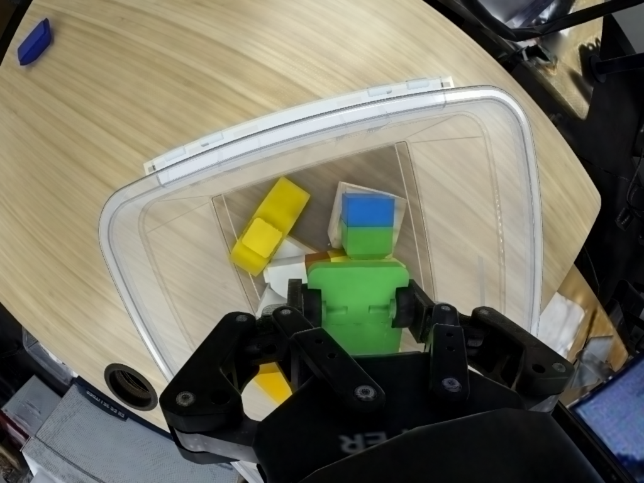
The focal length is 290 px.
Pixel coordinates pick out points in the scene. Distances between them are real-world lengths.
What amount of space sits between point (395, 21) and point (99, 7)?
13.82 inches

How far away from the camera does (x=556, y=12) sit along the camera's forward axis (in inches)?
11.64

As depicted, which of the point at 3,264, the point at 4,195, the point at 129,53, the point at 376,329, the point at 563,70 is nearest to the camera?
the point at 376,329

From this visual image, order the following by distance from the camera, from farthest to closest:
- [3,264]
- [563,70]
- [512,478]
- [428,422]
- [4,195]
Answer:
[563,70]
[3,264]
[4,195]
[428,422]
[512,478]

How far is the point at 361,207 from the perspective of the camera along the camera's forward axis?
191 mm

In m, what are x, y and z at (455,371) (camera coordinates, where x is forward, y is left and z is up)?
(0.076, -0.041, -0.039)

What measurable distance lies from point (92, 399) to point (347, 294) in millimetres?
752

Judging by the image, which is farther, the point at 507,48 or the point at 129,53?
the point at 507,48

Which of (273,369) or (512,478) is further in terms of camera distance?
(273,369)

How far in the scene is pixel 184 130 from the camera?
9.89 inches

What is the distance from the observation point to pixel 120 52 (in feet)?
0.721

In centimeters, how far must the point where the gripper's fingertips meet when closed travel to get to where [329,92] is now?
18.8

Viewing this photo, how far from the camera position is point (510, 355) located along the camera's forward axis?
100 millimetres

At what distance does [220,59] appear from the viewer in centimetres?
23.5

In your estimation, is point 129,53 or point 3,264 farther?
point 3,264

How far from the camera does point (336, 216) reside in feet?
0.796

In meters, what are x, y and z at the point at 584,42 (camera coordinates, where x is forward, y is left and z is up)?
(0.310, -0.518, 0.393)

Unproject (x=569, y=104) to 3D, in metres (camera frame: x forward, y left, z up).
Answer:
(0.345, -0.437, 0.243)

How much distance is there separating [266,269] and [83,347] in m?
0.346

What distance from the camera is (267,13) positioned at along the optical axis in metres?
0.224

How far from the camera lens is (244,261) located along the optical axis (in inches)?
10.08

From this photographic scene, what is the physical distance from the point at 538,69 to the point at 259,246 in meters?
0.506

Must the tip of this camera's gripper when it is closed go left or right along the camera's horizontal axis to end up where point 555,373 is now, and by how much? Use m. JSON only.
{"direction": "right", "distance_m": 0.063}

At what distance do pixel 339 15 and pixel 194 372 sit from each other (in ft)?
1.015

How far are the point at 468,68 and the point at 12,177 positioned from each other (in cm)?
60.0

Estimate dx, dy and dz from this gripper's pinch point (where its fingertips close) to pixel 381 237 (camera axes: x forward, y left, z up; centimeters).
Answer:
(2.5, -2.3, 3.3)

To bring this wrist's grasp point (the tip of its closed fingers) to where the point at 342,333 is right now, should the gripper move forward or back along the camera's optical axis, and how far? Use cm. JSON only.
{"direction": "back", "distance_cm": 1.9}
